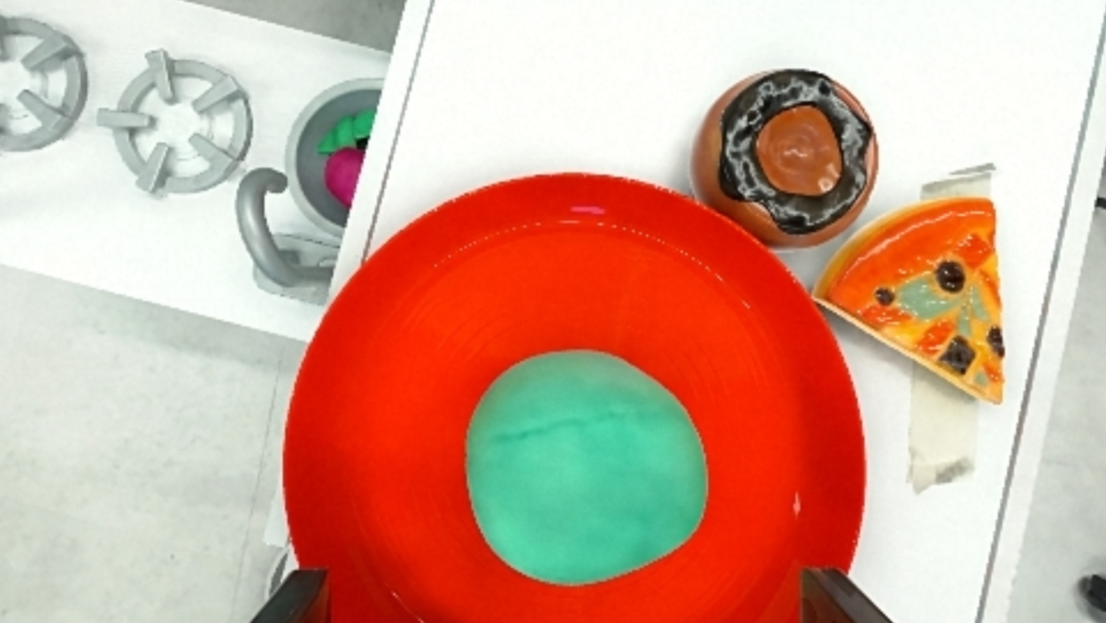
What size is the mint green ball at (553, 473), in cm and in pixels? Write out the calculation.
True size ≈ 6.1 cm
Opposite edges: (471, 501), (694, 426)
Size in pixels = √((694 - 471)² + (501 - 426)²) = 235 px
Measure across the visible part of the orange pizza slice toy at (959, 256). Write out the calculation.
True size ≈ 5.8 cm
Opposite edges: (901, 353), (992, 202)
Size in pixels = √((992 - 901)² + (353 - 202)²) = 176 px
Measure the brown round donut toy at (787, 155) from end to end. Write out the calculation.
True size ≈ 5.8 cm
Opposite edges: (711, 103), (864, 208)
Size in pixels = √((864 - 711)² + (208 - 103)²) = 186 px
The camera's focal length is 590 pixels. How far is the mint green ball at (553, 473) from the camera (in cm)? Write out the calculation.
Distance = focal length × true size / size in pixels = 590 × 6.1 / 235 = 15.3 cm
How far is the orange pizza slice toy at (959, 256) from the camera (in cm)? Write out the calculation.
Distance = focal length × true size / size in pixels = 590 × 5.8 / 176 = 19.4 cm
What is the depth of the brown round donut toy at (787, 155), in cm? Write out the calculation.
Distance = focal length × true size / size in pixels = 590 × 5.8 / 186 = 18.4 cm
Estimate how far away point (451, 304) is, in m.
0.205
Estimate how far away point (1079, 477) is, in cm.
101.8
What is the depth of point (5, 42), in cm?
57.4
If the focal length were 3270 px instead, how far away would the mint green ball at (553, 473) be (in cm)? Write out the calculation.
Distance = focal length × true size / size in pixels = 3270 × 6.1 / 235 = 84.9 cm
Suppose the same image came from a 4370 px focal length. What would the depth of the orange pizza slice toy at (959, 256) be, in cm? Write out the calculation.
Distance = focal length × true size / size in pixels = 4370 × 5.8 / 176 = 144.0 cm
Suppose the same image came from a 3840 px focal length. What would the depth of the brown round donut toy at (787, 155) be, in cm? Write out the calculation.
Distance = focal length × true size / size in pixels = 3840 × 5.8 / 186 = 119.7 cm
